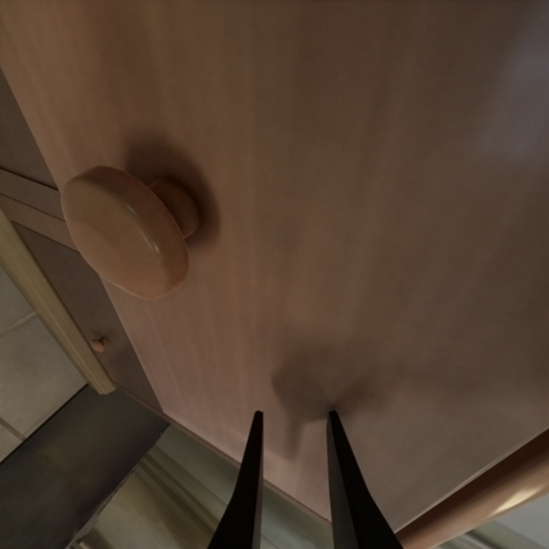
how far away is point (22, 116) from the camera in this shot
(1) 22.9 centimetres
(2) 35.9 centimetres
2
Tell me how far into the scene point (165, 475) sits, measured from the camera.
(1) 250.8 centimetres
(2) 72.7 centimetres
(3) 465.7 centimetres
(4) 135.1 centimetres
4
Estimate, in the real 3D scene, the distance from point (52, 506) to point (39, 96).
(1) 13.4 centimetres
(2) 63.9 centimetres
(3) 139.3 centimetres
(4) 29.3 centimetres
3
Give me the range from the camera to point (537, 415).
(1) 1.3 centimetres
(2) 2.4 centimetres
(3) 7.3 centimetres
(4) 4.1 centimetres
3
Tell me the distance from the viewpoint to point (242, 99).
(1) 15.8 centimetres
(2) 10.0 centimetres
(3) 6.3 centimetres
3
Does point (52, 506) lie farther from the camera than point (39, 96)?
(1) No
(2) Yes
2
